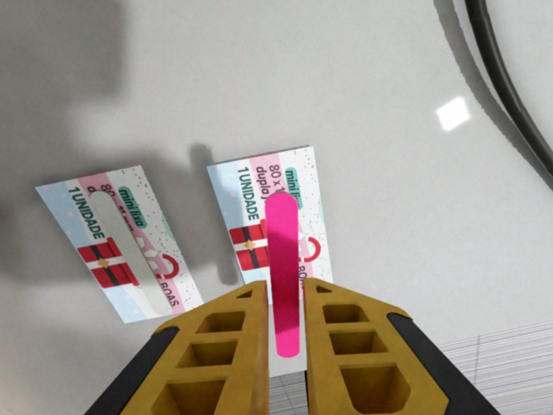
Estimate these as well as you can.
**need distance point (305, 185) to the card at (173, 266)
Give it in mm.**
84 mm.

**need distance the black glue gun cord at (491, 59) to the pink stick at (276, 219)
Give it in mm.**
103 mm.

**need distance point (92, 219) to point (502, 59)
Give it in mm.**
191 mm.

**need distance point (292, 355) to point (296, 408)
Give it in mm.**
1896 mm.

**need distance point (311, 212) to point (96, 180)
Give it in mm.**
102 mm.

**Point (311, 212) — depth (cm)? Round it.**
13 cm.

